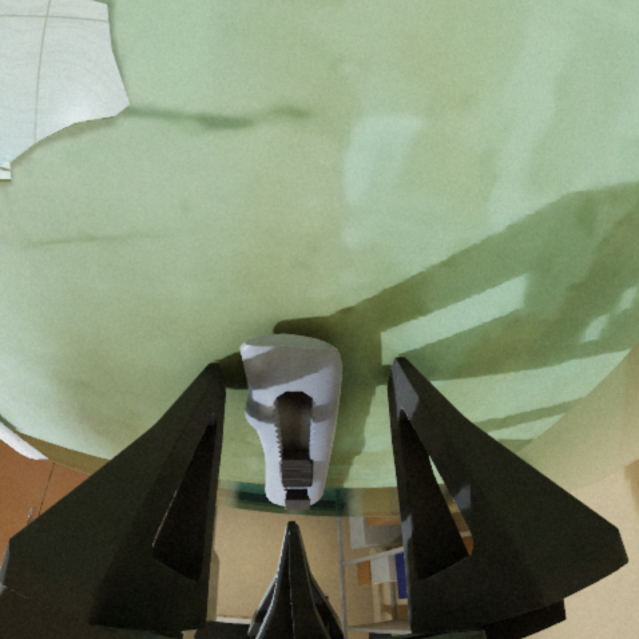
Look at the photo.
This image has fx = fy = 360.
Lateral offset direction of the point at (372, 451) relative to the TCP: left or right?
right
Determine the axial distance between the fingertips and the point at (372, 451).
around 0.006 metres
